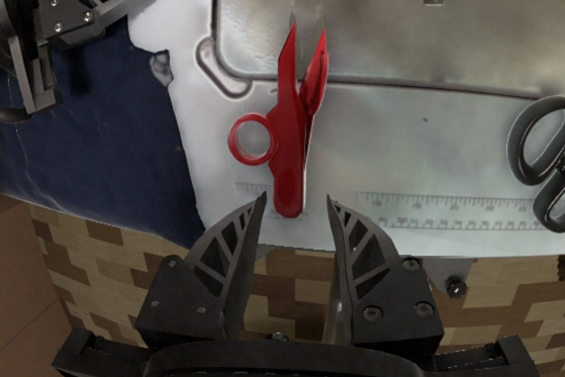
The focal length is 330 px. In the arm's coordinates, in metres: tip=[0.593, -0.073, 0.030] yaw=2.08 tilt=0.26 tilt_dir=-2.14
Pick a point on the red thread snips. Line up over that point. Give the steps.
Red thread snips: at (293, 155)
Where the gripper would land: (311, 166)
Gap right in the picture ≈ -0.009 m
Gap up in the picture ≈ 0.011 m
Picture right, in the arm's axes = (cos(yaw), sin(yaw)) = (cos(2.08), sin(2.08)) = (-0.487, 0.873)
Picture up, in the arm's axes = (-sin(yaw), cos(yaw)) = (-0.873, -0.487)
Move = gap right × picture right + gap up × picture up = -0.009 × (-0.487, 0.873) + 0.011 × (-0.873, -0.487) = (-0.005, -0.013) m
Target = tip + move = (0.593, -0.073) + (-0.005, -0.013) = (0.588, -0.086) m
Length of the move = √((-0.005)² + (-0.013)²) = 0.014 m
Lined up before the move (within 0.02 m)? 0.014 < 0.02, so yes
